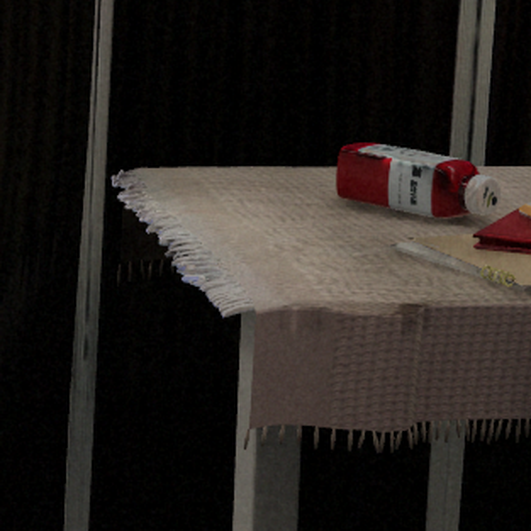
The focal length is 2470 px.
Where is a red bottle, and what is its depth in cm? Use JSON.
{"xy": [370, 182], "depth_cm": 260.0}
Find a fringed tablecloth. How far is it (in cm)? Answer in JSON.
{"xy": [355, 350], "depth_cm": 216.0}
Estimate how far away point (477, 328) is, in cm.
219.7
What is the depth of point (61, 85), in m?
2.806
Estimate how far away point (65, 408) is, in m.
2.975
